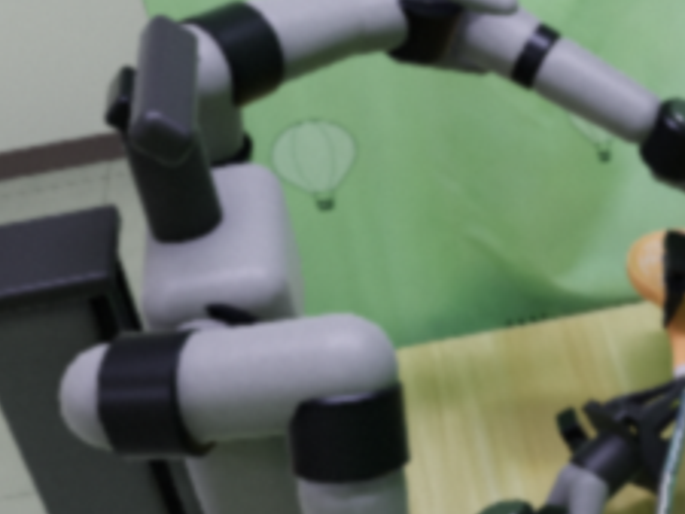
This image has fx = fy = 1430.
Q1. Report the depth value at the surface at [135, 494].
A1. around 1.26 metres

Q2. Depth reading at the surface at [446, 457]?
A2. around 1.61 metres

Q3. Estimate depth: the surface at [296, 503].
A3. around 1.24 metres

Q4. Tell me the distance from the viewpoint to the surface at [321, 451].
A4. around 1.00 metres

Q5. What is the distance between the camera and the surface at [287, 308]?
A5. around 1.12 metres

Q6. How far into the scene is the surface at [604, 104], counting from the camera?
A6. around 1.35 metres

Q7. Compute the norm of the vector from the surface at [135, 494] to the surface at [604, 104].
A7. around 0.56 metres

